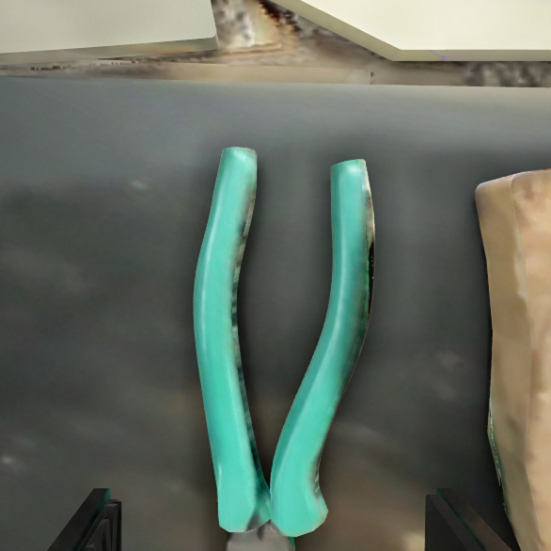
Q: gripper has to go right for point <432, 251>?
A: Yes
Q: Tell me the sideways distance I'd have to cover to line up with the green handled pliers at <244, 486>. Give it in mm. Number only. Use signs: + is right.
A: -7
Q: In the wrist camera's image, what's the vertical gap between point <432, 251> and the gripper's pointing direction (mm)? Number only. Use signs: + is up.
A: 64
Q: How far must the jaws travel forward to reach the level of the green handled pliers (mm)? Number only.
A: 34
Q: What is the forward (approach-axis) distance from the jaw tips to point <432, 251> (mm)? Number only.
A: 49
